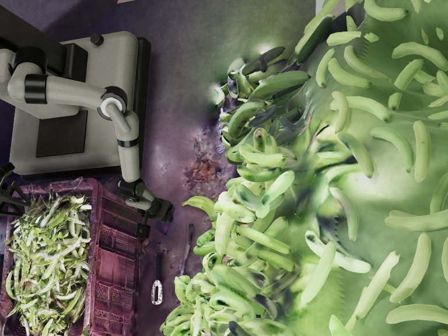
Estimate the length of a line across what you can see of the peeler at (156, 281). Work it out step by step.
Actual size: about 16.2 cm
Edge pixels: (156, 255), (156, 304)
Size in pixels = 304 - 255 = 49 px
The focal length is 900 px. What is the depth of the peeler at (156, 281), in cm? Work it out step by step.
Depth = focal length * actual size / size in pixels = 900 * 16.2 / 49 = 297.6 cm
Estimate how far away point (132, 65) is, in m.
3.067
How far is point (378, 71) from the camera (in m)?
2.353
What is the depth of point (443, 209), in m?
2.008
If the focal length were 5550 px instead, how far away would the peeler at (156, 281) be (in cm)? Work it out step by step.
Depth = focal length * actual size / size in pixels = 5550 * 16.2 / 49 = 1834.9 cm
